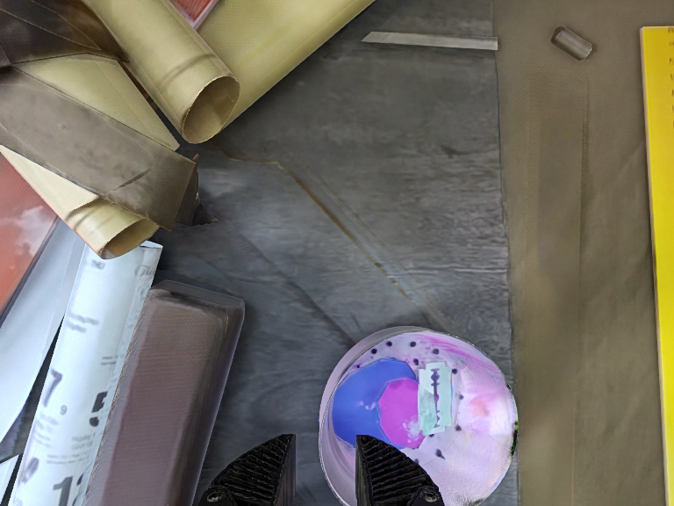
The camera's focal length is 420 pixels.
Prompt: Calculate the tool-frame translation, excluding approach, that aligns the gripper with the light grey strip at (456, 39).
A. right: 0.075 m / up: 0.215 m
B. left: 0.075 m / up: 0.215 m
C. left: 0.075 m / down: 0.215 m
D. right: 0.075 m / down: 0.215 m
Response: A

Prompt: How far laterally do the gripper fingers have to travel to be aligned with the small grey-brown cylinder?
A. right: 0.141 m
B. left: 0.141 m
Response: A

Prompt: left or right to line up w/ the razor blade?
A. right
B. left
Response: A

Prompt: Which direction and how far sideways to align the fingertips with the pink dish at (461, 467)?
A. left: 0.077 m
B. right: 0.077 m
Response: B

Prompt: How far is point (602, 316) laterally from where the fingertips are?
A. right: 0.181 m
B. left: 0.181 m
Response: A

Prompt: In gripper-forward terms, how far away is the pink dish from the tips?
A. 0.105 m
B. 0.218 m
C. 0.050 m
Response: C

